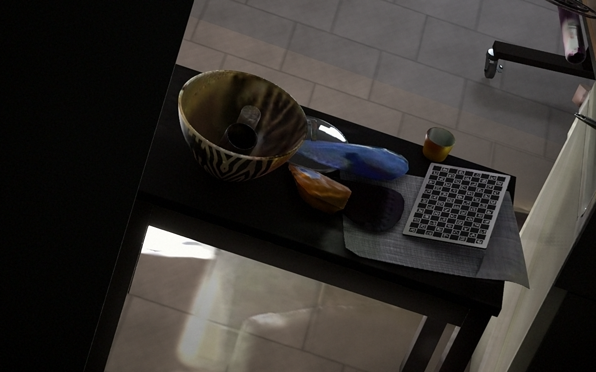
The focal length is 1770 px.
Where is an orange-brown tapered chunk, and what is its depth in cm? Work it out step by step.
Location: (335, 197)
Endpoints: (294, 179), (345, 204)
Span in pixels = √((345 - 294)² + (204 - 179)²) = 57 px
Real span ≈ 13.7 cm
Distance = focal length × real span / span in pixels = 1770 × 13.7 / 57 = 425.4 cm
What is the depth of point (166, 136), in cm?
419.5
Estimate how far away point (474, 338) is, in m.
4.160
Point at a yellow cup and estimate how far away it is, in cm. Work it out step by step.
Location: (432, 147)
Endpoints: (427, 158), (446, 129)
Span in pixels = √((446 - 427)² + (158 - 129)²) = 35 px
Real span ≈ 8.7 cm
Distance = focal length × real span / span in pixels = 1770 × 8.7 / 35 = 440.0 cm
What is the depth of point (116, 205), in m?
4.048
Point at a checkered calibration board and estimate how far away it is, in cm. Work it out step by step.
Location: (442, 195)
Endpoints: (416, 198), (498, 213)
Span in pixels = √((498 - 416)² + (213 - 198)²) = 83 px
Real span ≈ 20.1 cm
Distance = focal length × real span / span in pixels = 1770 × 20.1 / 83 = 428.6 cm
